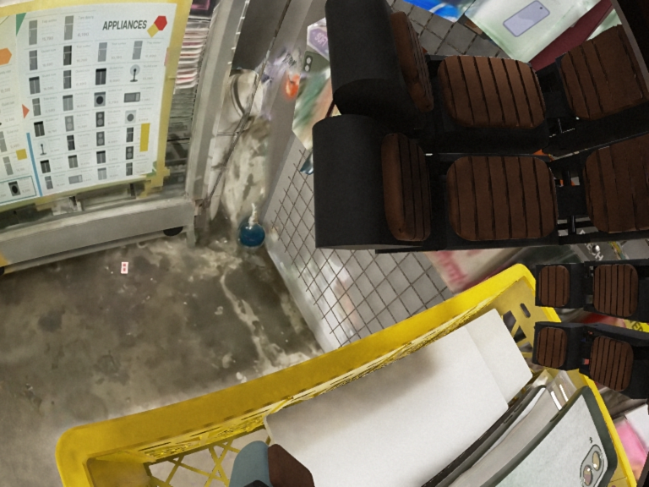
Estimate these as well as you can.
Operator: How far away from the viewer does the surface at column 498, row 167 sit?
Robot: approximately 0.061 metres
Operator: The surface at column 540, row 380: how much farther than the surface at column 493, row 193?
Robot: approximately 0.160 metres
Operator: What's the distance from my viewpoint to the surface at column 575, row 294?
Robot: approximately 0.110 metres
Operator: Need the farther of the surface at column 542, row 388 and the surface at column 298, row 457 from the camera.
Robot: the surface at column 542, row 388
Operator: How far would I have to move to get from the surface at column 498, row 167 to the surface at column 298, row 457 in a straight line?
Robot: approximately 0.147 metres
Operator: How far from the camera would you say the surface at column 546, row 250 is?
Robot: approximately 0.289 metres
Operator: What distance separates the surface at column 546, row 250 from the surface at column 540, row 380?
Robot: approximately 0.138 metres
